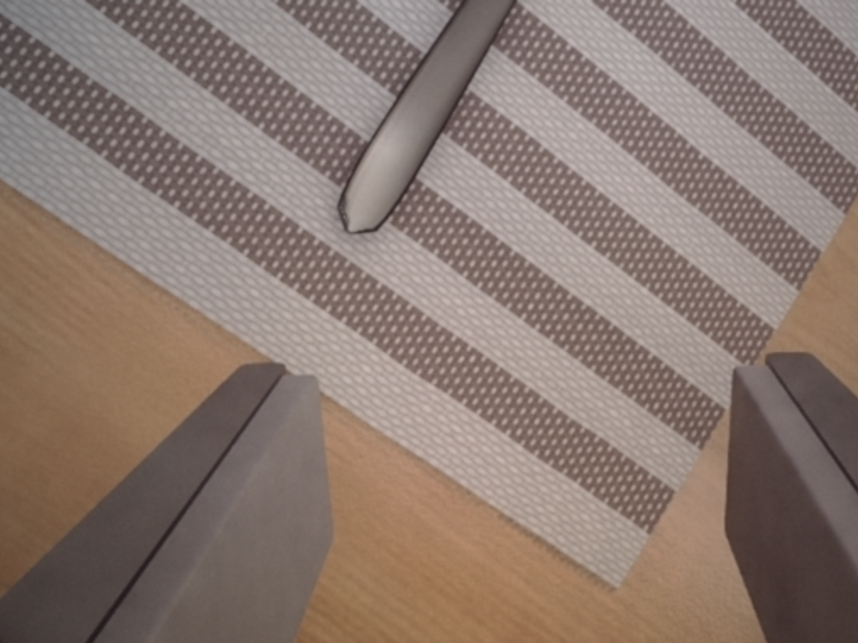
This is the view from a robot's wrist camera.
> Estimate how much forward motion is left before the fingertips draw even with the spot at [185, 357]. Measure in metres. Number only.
0.095
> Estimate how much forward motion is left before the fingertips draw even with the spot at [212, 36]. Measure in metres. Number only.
0.115
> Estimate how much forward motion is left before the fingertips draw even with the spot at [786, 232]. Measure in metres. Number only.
0.141
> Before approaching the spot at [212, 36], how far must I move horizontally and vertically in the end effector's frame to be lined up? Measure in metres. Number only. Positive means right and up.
[-0.063, +0.037]
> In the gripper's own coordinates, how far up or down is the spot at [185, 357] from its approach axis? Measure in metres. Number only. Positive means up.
-0.024
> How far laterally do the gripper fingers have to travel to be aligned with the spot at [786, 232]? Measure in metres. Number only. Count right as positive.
+0.061
